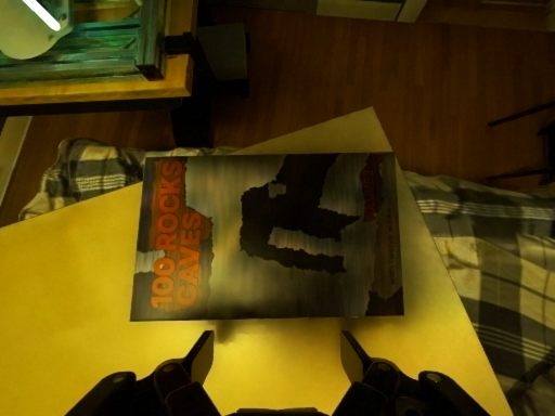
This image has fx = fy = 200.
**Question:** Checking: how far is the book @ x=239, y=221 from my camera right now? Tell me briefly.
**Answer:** About 12.9 cm.

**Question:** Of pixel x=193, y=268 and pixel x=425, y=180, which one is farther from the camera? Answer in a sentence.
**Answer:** The farther one is pixel x=425, y=180.

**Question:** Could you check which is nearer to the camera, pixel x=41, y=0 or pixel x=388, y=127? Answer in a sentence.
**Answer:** It looks like pixel x=41, y=0 is nearer.

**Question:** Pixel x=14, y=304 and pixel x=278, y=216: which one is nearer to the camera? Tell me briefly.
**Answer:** Pixel x=278, y=216, by the look of it.

